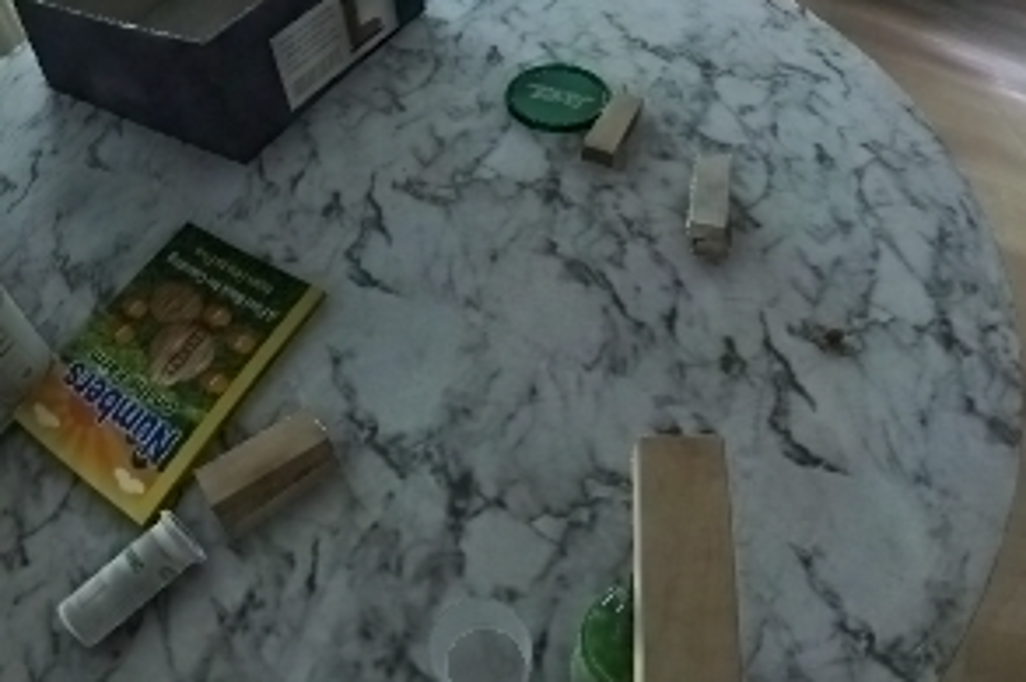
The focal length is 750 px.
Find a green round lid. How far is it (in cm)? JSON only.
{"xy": [558, 96], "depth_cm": 61.1}
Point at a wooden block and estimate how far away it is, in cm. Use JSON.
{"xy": [670, 501], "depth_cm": 19.3}
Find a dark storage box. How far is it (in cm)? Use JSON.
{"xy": [194, 47], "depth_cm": 47.3}
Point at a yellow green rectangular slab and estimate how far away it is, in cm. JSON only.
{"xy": [176, 358], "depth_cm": 43.5}
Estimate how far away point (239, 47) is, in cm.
50.0
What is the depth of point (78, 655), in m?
0.318
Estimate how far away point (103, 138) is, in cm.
58.7
